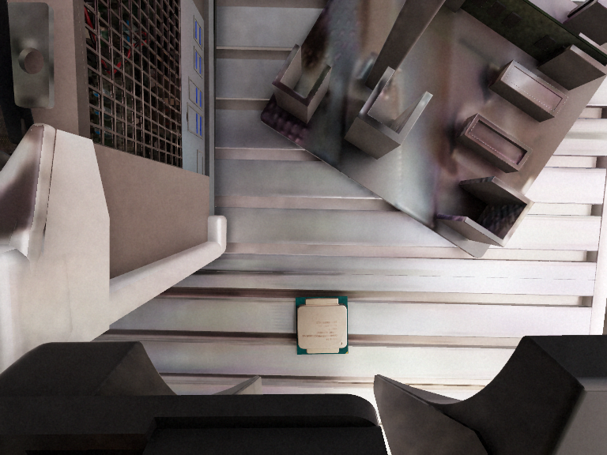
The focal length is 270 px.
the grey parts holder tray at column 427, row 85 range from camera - 22 centimetres.
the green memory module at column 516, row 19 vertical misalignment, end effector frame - Up: 20 centimetres.
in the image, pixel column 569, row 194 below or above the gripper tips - Above.
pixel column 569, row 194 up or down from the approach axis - Up.
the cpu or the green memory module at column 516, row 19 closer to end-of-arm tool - The cpu.
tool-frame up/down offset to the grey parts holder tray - Up: 16 centimetres.
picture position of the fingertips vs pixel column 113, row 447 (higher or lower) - Higher.
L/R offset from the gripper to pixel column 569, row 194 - Right: 22 centimetres.
